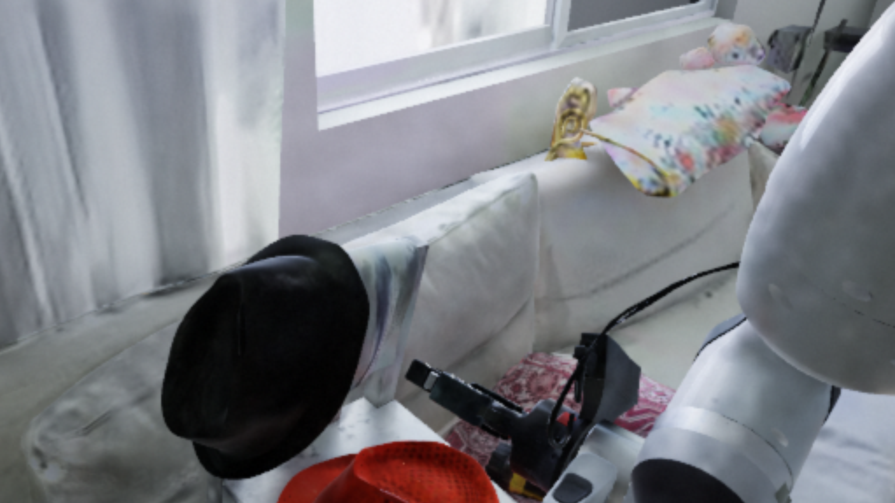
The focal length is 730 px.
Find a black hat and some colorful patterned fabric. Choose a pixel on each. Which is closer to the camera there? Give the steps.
Black hat: pixel (244, 412), depth ≈ 68.1 cm
Colorful patterned fabric: pixel (706, 135), depth ≈ 150.1 cm
Comparison: 68.1 < 150.1
Answer: black hat
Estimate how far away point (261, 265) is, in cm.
71.9
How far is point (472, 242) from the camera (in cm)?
120.8
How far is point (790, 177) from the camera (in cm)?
28.6
